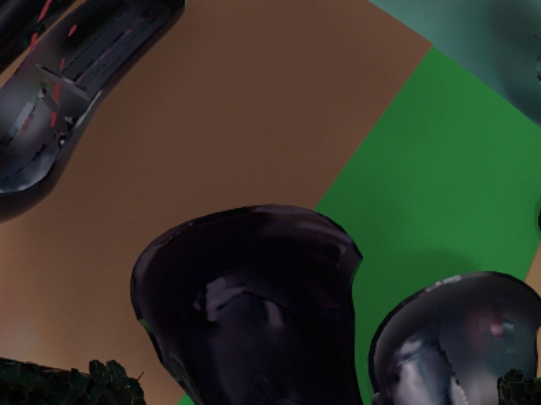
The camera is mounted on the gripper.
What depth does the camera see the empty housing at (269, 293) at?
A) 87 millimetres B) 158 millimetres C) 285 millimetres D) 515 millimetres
B) 158 millimetres
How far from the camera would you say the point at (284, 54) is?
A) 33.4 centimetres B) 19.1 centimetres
B) 19.1 centimetres
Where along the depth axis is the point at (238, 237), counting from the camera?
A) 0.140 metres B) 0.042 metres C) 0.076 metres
A) 0.140 metres
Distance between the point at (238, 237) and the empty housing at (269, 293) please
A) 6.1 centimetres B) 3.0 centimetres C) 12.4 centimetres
B) 3.0 centimetres
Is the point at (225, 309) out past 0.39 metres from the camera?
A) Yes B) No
B) No
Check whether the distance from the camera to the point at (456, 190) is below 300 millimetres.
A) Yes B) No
A) Yes
